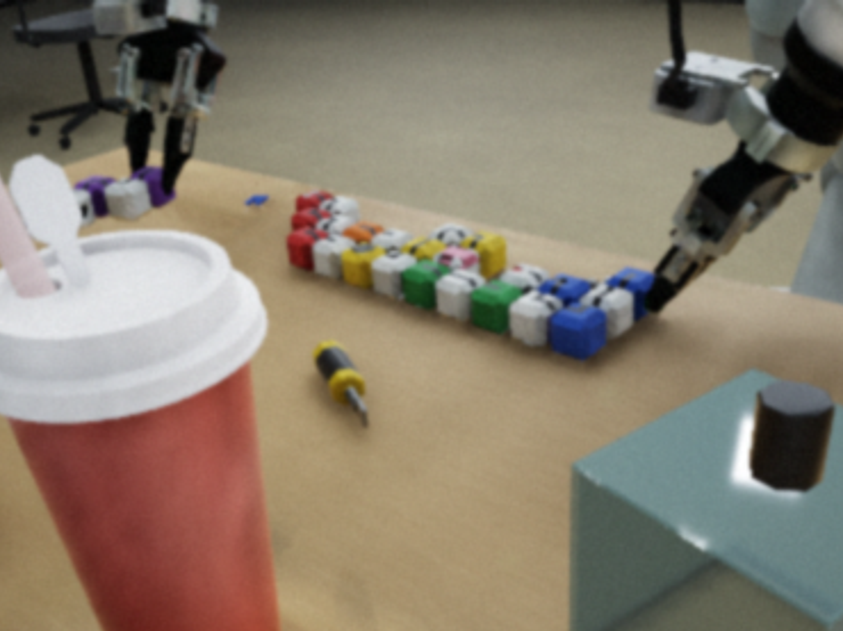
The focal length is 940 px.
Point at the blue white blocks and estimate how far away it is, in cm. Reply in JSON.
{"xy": [602, 315], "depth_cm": 58.5}
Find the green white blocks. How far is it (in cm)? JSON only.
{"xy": [418, 279], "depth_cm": 66.2}
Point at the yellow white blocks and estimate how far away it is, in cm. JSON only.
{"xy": [486, 249], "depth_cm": 69.4}
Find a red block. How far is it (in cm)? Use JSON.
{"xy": [322, 231], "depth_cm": 75.2}
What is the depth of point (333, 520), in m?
0.476
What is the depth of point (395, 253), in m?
0.690
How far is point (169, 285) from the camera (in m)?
0.281
